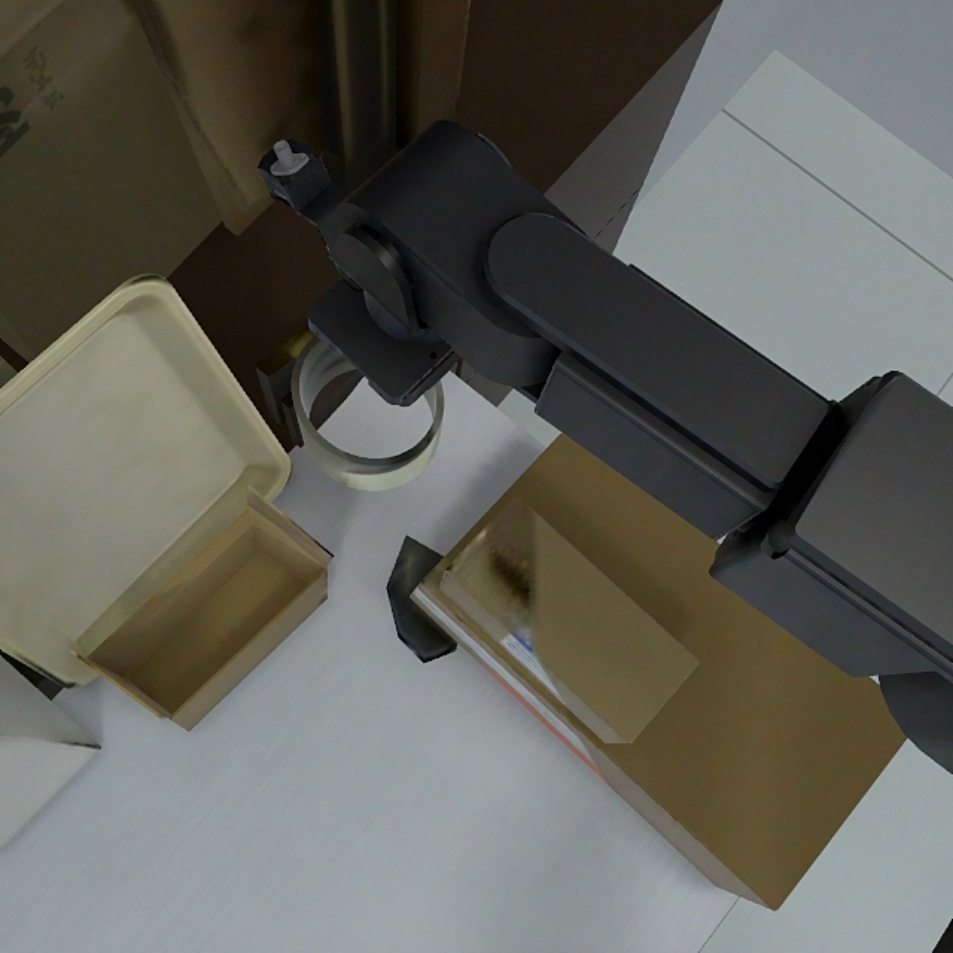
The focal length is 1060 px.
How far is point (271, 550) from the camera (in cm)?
84.2
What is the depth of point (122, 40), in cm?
70.5
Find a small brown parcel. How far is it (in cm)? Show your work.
Location: (574, 649)
Endpoints: (473, 538), (659, 708)
Size in the image = √((659 − 473)² + (708 − 538)²) = 252 px
Real size ≈ 16.0 cm
Depth = focal length × real size / size in the image = 1060 × 16.0 / 252 = 67.3 cm
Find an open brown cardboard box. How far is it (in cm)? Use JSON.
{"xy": [189, 678], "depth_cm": 84.0}
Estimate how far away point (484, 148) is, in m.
0.443
